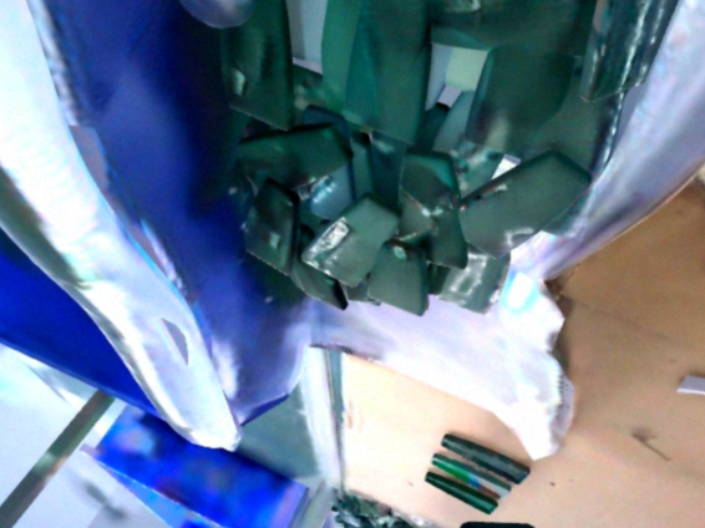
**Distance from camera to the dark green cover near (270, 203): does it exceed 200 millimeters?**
yes

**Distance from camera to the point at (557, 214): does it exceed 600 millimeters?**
no

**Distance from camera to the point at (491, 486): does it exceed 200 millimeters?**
yes

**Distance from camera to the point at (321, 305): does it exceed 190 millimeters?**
yes

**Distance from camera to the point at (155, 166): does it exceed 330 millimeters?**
no

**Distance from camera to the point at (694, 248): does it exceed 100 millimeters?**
yes

